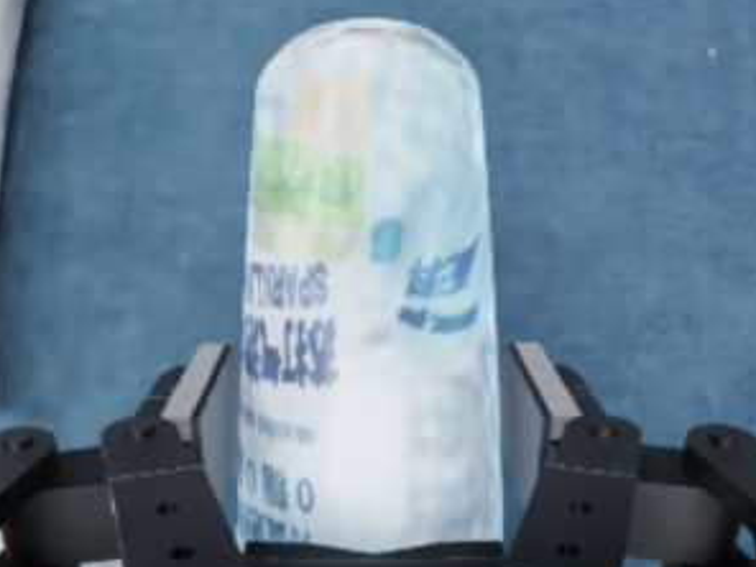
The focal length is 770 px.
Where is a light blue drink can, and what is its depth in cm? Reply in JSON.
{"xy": [340, 351], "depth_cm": 13.7}
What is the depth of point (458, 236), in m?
0.15
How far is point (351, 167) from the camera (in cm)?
15.0
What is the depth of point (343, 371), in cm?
13.6
